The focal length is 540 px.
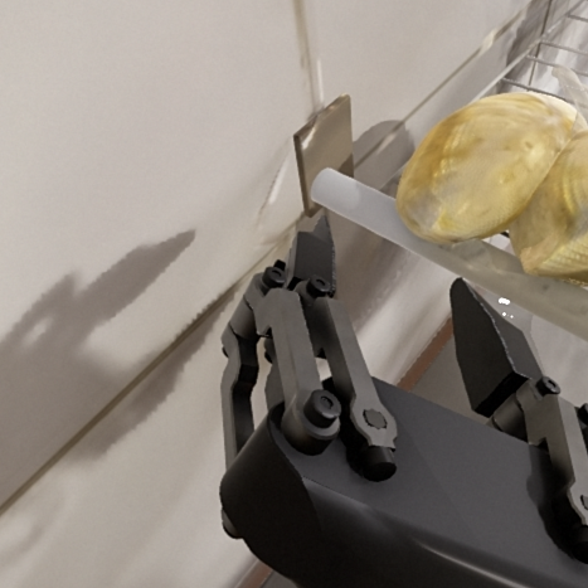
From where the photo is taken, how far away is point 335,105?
0.292 metres

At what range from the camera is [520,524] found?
0.117 metres

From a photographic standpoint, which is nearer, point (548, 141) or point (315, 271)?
point (315, 271)

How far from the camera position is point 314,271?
0.516ft

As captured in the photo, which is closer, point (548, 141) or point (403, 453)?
point (403, 453)

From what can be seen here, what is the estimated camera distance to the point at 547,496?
128 millimetres

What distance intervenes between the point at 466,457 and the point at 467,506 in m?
0.013

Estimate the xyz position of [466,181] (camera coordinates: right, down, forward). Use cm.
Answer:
(8.3, -5.4, 25.8)

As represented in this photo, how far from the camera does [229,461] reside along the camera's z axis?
0.424ft

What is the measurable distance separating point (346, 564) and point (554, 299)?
0.198m

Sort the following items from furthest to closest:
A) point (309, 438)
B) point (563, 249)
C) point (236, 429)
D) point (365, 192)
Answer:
point (365, 192) > point (563, 249) > point (236, 429) > point (309, 438)

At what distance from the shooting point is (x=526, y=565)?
0.110m

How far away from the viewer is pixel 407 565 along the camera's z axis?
9.3cm

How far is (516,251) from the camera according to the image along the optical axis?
272 millimetres

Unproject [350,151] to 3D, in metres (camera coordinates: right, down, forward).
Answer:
(0.035, -0.088, 0.327)

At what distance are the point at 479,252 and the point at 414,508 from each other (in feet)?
0.619

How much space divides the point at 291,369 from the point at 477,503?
47 millimetres
